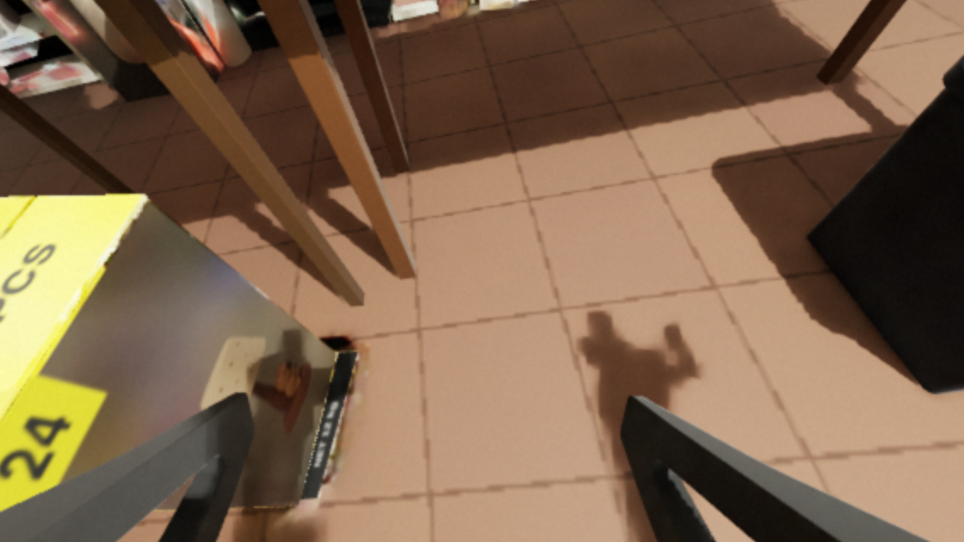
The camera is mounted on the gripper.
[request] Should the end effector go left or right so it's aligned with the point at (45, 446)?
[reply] Left, no doubt.
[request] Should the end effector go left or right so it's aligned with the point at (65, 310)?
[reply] Left, no doubt.
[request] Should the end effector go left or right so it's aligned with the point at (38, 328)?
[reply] Left, no doubt.
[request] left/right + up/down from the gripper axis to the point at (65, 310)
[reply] Shift 13.7 inches to the left and 4.2 inches down.
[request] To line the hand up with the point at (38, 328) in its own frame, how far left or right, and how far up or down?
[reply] To center the point at (38, 328) on the tool axis, the gripper moves 14.5 inches to the left and 4.8 inches down.
